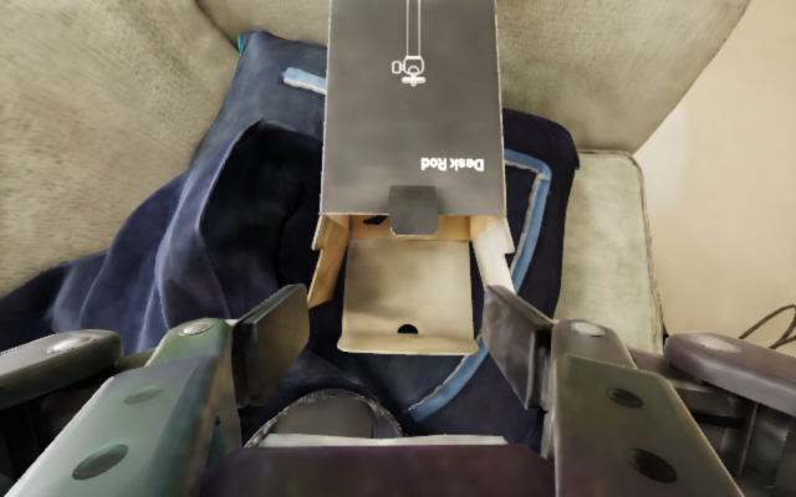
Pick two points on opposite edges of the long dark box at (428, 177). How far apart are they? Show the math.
True size ≈ 8.6 cm
Edges: (322, 177), (504, 177)
Size in the image = 504 − 322 = 182 px
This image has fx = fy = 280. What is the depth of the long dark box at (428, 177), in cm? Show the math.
Distance from the camera = focal length × true size / size in the image = 280 × 8.6 / 182 = 13.2 cm
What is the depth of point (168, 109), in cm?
25.8
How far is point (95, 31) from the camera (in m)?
0.214
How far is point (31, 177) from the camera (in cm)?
18.3
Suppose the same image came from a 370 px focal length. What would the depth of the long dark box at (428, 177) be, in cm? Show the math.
Distance from the camera = focal length × true size / size in the image = 370 × 8.6 / 182 = 17.5 cm
